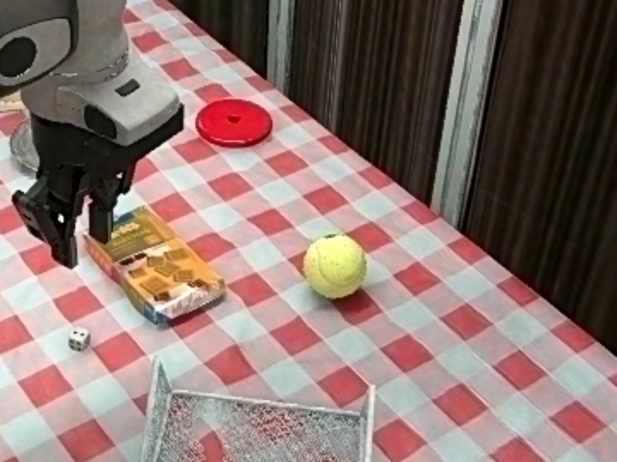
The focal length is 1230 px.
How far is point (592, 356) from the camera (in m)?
1.257
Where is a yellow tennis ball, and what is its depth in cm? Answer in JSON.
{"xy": [336, 269], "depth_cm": 127.5}
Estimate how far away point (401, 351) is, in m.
1.260
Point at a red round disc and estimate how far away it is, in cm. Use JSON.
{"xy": [251, 127], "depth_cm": 153.7}
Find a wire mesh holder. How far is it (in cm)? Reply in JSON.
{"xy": [167, 389], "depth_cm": 117.8}
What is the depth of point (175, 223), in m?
1.398
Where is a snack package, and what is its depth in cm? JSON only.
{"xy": [151, 279], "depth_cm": 128.9}
